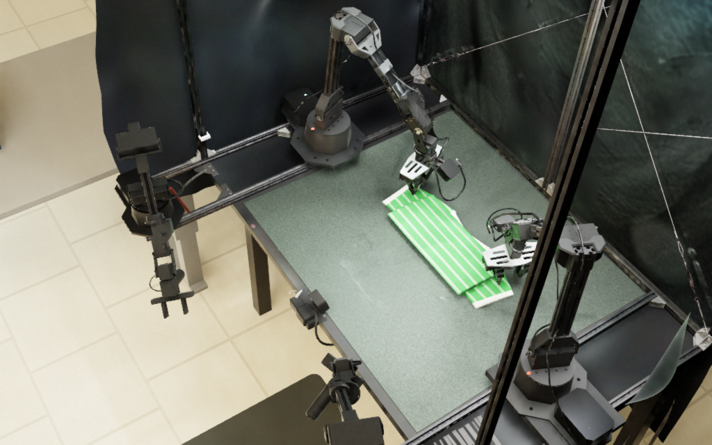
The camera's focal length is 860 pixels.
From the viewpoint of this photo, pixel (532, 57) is 2.2 metres away.
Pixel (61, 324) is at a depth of 3.0 metres.
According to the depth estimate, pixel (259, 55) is 2.4 metres from the camera.
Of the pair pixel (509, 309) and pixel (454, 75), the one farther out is pixel (454, 75).
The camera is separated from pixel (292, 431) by 2.7 metres.
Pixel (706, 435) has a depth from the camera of 2.8 metres.
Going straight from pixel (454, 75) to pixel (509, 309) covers 0.8 metres.
